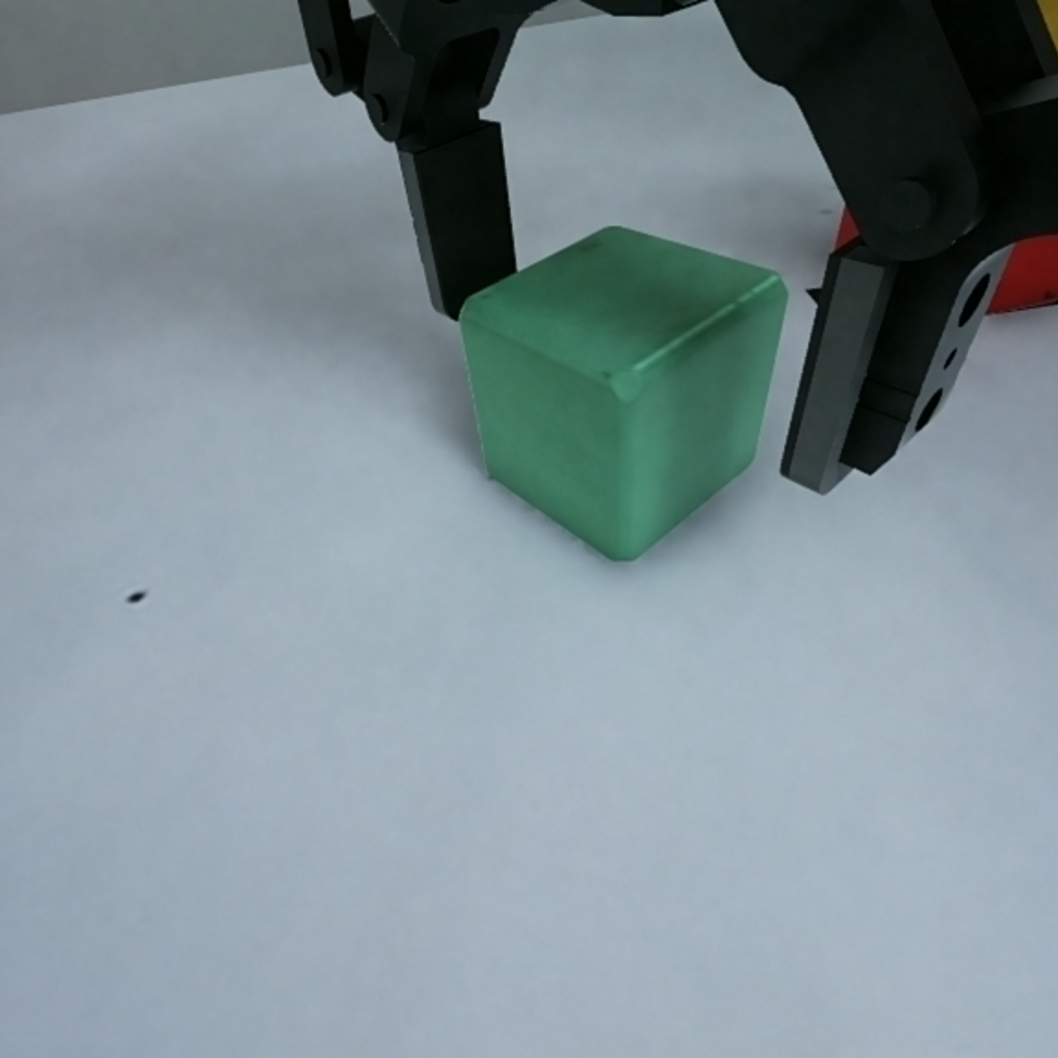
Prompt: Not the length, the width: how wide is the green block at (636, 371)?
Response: 6.9 centimetres

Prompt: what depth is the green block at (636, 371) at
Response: 10.7 centimetres

